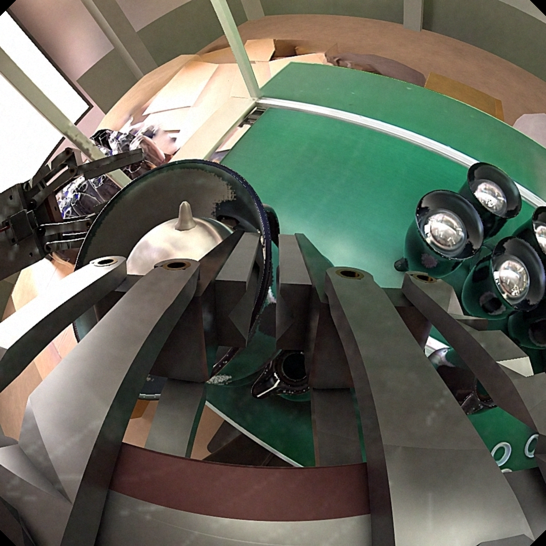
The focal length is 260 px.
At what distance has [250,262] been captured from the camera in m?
0.074

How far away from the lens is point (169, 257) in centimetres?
12.3

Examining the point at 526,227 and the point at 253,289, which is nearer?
the point at 253,289

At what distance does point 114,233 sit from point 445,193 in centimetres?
47.1

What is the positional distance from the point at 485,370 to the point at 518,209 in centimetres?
53.7

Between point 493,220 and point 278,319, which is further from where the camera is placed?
point 493,220

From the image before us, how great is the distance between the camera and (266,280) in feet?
0.326

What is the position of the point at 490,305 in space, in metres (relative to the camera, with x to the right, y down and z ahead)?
(0.373, 0.056, 0.330)

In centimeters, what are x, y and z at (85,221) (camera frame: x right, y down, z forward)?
(-17.7, -4.8, 19.6)

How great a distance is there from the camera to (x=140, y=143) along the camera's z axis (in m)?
1.005

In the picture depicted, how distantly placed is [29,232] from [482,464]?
0.269 m

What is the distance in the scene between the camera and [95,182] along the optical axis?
99.1 centimetres

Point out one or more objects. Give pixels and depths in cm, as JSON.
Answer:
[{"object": "upturned kettle", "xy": [436, 254], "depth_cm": 34.7}]

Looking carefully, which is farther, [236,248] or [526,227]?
[526,227]

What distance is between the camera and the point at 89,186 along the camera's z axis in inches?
42.55

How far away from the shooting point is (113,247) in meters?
0.154

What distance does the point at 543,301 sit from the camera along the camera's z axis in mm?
280
